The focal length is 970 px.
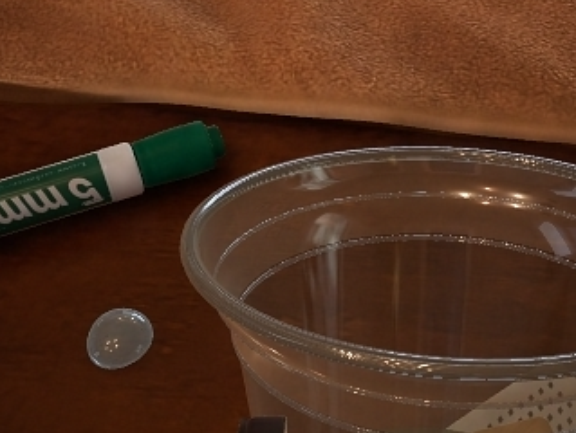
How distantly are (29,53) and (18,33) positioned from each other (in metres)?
0.011

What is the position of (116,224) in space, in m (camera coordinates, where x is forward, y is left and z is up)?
(0.318, 0.056, -0.003)

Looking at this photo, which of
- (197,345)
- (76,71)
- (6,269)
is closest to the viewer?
(197,345)

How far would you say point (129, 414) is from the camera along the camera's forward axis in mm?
275

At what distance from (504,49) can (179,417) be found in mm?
173

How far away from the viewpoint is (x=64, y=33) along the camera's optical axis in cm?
36.4

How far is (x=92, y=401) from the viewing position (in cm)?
27.8

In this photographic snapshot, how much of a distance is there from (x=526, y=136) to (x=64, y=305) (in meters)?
0.162

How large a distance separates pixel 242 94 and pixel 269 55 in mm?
17

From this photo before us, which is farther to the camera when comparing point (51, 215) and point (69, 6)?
point (69, 6)

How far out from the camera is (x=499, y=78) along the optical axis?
0.338 m

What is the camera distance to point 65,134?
344mm

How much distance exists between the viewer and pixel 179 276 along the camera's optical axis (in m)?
0.304

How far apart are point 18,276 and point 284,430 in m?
0.180

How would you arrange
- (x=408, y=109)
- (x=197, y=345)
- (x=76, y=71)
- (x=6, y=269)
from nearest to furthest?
(x=197, y=345)
(x=6, y=269)
(x=408, y=109)
(x=76, y=71)

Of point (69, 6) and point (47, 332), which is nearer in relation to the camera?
point (47, 332)

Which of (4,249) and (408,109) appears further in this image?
(408,109)

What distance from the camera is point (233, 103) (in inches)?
13.56

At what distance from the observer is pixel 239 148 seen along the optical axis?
33.6cm

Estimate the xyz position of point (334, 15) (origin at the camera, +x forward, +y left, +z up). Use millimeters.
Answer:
(360, -17, 74)

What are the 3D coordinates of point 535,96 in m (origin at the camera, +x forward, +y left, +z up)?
(0.333, -0.085, 0.041)

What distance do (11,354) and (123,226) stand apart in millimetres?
55

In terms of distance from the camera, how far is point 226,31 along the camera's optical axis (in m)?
0.361
